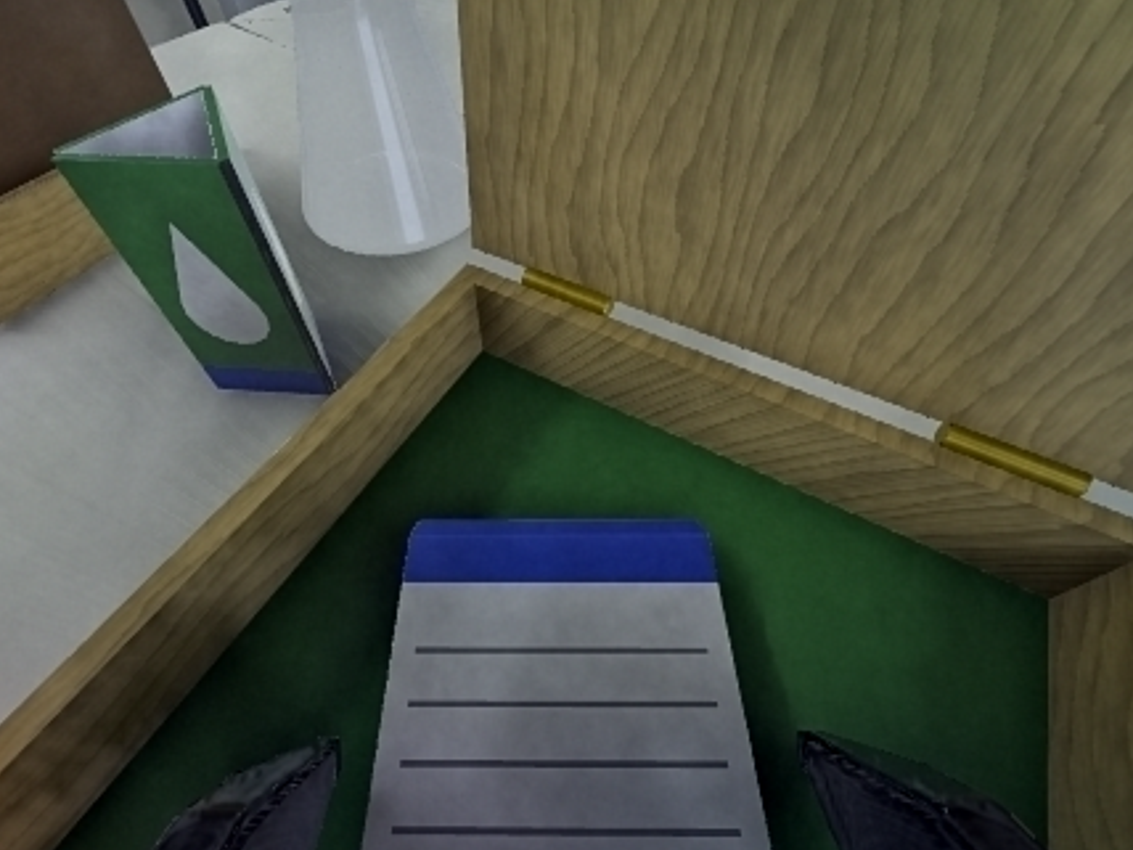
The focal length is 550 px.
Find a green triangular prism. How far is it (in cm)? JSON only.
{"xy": [260, 334], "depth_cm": 17.9}
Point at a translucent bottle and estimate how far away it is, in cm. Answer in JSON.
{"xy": [411, 157], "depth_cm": 22.7}
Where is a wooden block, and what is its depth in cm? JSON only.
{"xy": [35, 250], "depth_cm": 22.6}
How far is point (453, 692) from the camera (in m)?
0.091
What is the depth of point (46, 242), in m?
0.229
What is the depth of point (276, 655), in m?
0.103
